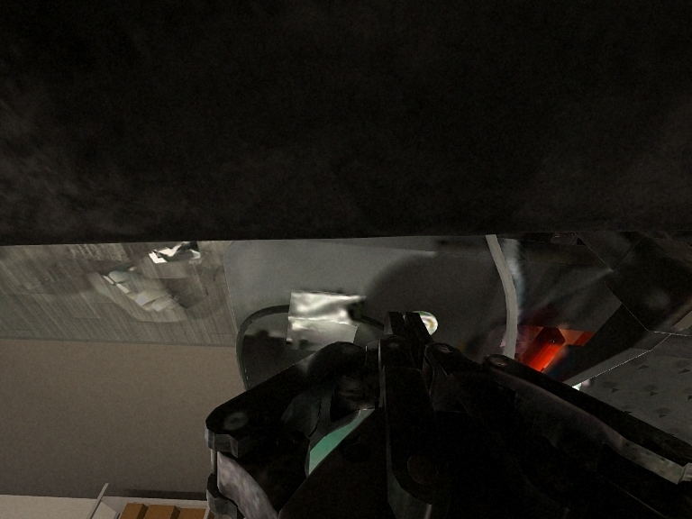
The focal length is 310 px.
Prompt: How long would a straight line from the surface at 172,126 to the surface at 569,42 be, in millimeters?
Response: 92 millimeters

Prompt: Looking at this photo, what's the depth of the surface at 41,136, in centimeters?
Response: 8.1 centimeters

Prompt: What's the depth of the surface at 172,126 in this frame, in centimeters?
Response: 7.8 centimeters

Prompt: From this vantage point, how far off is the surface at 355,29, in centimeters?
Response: 6.5 centimeters

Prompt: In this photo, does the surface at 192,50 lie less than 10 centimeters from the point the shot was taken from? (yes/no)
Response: Yes

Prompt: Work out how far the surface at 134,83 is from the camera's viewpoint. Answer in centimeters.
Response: 7.3 centimeters

